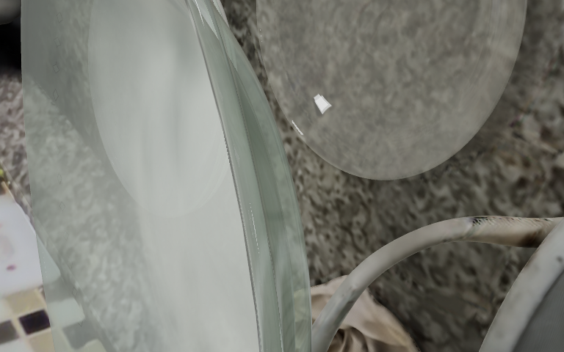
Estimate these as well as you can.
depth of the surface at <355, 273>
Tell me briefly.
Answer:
Somewhere near 8.0 inches.
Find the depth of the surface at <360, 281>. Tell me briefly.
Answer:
Depth: 8.0 inches.
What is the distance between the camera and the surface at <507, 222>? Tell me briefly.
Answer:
Approximately 8.6 inches.
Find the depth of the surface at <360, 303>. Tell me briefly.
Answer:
Depth: 17.2 inches.
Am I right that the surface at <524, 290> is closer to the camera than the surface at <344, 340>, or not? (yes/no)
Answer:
Yes
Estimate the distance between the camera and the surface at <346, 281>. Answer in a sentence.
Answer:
I'd say 8.1 inches.
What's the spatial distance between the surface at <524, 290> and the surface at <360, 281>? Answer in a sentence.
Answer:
It's about 2.3 inches.
